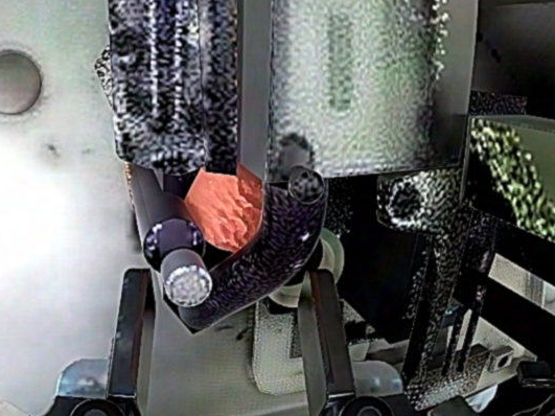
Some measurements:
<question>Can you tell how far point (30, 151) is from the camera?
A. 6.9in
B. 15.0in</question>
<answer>A</answer>
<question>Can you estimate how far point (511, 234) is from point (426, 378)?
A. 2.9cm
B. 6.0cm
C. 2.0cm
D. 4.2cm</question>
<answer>B</answer>
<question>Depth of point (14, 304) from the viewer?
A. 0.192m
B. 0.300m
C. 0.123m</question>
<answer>A</answer>
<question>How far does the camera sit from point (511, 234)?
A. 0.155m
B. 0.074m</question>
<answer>A</answer>
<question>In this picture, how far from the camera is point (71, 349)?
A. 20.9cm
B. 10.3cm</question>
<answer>A</answer>
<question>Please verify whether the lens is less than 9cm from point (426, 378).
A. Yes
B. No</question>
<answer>B</answer>
